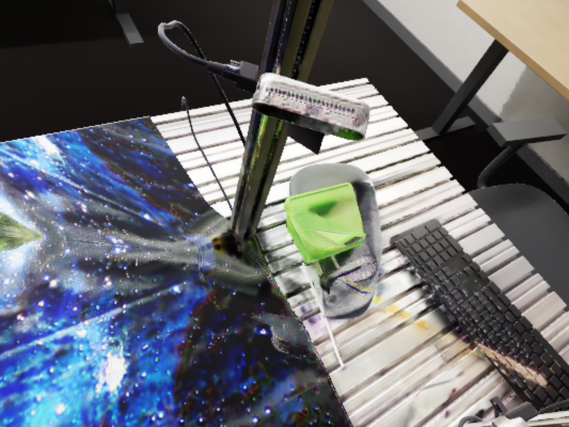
**From where this photo was taken, how far away is the spot at (433, 184), in inches? Tell me briefly.**
Estimated at 30.2 in.

**From where this photo was taken, how far away is the green tub at (329, 208), in inches? Tell me briefly.**
Estimated at 22.6 in.

**From where this photo was taken, how far away is the keyboard at (472, 303), in inches? Tell me briefly.**
Estimated at 23.5 in.

